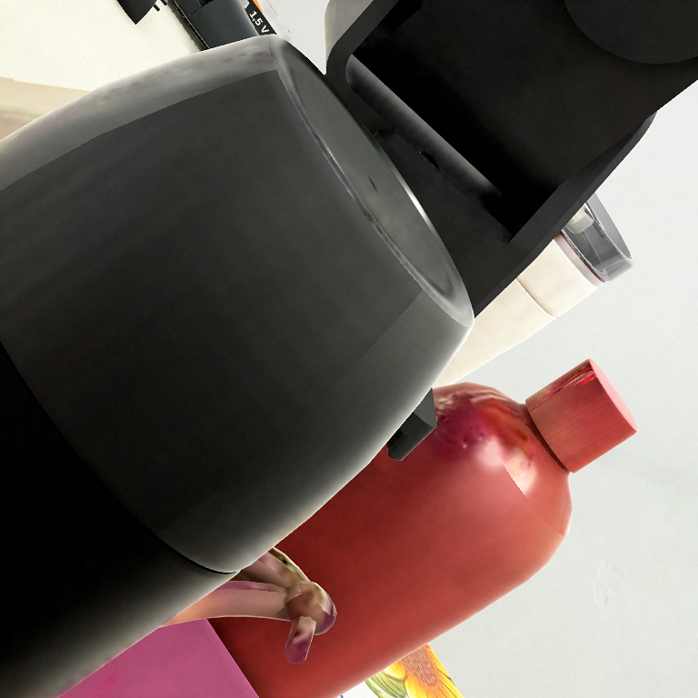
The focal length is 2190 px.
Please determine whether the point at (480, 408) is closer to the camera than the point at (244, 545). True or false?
false
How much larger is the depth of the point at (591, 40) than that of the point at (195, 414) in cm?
The point at (591, 40) is farther by 11.0cm.
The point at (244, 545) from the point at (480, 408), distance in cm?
It's about 34.7cm.
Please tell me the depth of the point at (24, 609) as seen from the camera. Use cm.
42.2cm.
